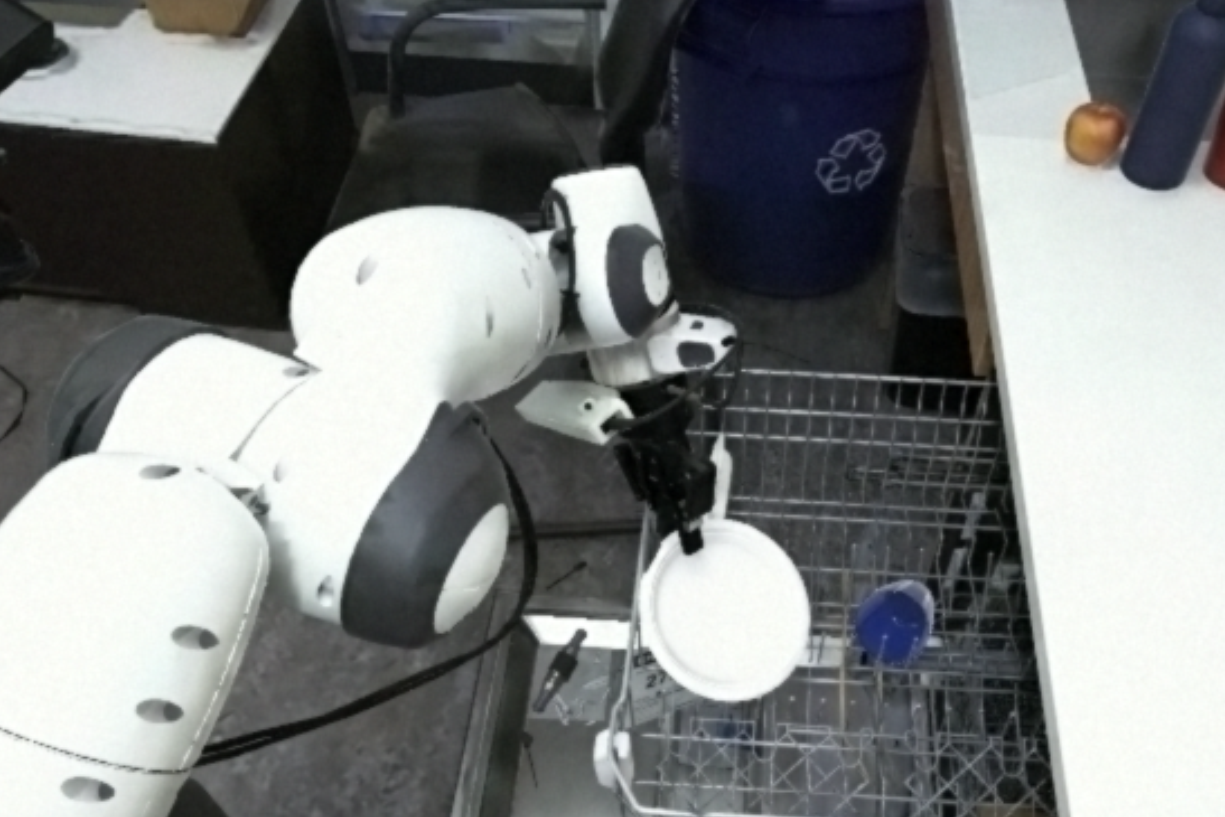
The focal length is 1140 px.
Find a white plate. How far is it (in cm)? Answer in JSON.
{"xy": [697, 603], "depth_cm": 109.2}
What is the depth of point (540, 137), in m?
1.97
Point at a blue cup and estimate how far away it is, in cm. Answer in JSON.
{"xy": [899, 616], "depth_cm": 121.7}
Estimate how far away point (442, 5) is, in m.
1.83
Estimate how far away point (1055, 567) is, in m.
0.93
